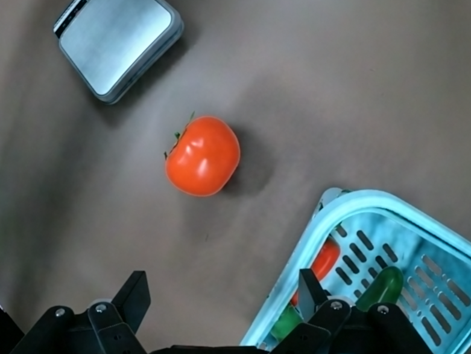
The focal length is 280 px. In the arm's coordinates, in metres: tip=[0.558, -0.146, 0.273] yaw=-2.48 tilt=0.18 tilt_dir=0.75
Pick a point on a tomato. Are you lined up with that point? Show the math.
Tomato: at (193, 157)
Going straight down, the gripper lands at: (258, 206)
Offset right in the picture ≈ -0.048 m
Offset up in the picture ≈ 0.065 m
Picture right, in the arm's axes = (cos(yaw), sin(yaw)) = (cos(-2.48), sin(-2.48)) = (-0.789, -0.614)
Picture up, in the arm's axes = (-sin(yaw), cos(yaw)) = (0.614, -0.789)
Move = offset right · picture right + offset up · picture up = -0.048 · (-0.789, -0.614) + 0.065 · (0.614, -0.789) = (0.078, -0.022) m
Goal = tip + move = (0.558, -0.146) + (0.078, -0.022) = (0.636, -0.168) m
Length of the move = √(0.078² + (-0.022)²) = 0.081 m
Lined up (within 0.02 m)? 0.081 ≥ 0.02, so no
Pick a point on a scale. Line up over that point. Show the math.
Scale: at (137, 32)
Going straight down, the gripper lands at: (258, 206)
Offset right in the picture ≈ -0.133 m
Offset up in the picture ≈ 0.220 m
Picture right, in the arm's axes = (cos(yaw), sin(yaw)) = (cos(-2.48), sin(-2.48)) = (-0.789, -0.614)
Picture up, in the arm's axes = (-sin(yaw), cos(yaw)) = (0.614, -0.789)
Move = offset right · picture right + offset up · picture up = -0.133 · (-0.789, -0.614) + 0.220 · (0.614, -0.789) = (0.240, -0.092) m
Goal = tip + move = (0.558, -0.146) + (0.240, -0.092) = (0.798, -0.238) m
Length of the move = √(0.240² + (-0.092)²) = 0.257 m
Lined up before moving (within 0.02 m)? 0.257 ≥ 0.02, so no
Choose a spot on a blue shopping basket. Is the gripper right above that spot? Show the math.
Blue shopping basket: at (393, 222)
Going straight down, the gripper lands at: (258, 206)
Offset right in the picture ≈ 0.170 m
Offset up in the picture ≈ -0.014 m
Picture right, in the arm's axes = (cos(yaw), sin(yaw)) = (cos(-2.48), sin(-2.48)) = (-0.789, -0.614)
Picture up, in the arm's axes = (-sin(yaw), cos(yaw)) = (0.614, -0.789)
Move = offset right · picture right + offset up · picture up = 0.170 · (-0.789, -0.614) + (-0.014) · (0.614, -0.789) = (-0.143, -0.093) m
Goal = tip + move = (0.558, -0.146) + (-0.143, -0.093) = (0.415, -0.239) m
Length of the move = √((-0.143)² + (-0.093)²) = 0.171 m
Lined up (within 0.02 m)? 0.171 ≥ 0.02, so no
